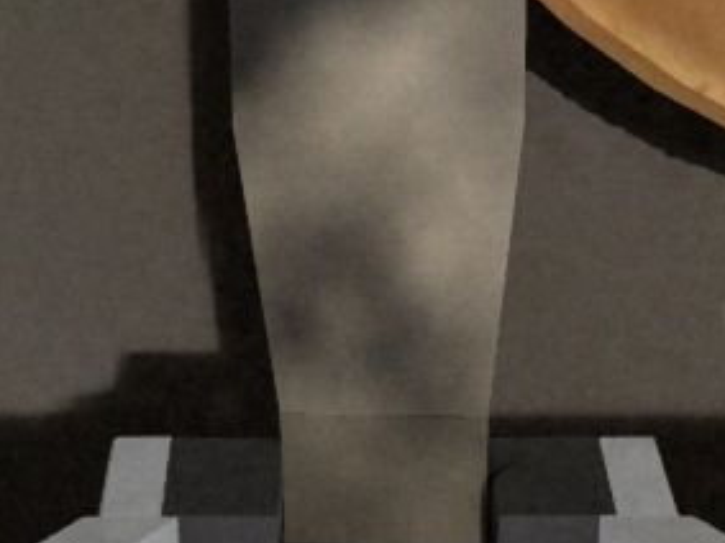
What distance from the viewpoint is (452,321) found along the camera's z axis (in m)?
0.20

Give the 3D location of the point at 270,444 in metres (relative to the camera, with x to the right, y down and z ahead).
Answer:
(-0.008, 0.015, 0.197)

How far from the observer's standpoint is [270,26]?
0.20 m

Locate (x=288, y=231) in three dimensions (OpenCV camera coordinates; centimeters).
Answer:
(-0.6, -0.3, 20.1)

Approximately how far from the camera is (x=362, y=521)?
200mm

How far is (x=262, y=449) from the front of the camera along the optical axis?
0.643 ft

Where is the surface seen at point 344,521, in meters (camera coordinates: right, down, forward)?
(-0.002, 0.022, 0.201)

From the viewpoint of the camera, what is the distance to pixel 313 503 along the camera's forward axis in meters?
0.20

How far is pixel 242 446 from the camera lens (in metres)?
0.20

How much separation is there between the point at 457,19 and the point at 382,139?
0.01 metres

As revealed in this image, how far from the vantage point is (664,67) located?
29.9cm

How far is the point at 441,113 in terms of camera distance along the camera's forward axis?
0.20 m

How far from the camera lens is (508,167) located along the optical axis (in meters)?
0.20
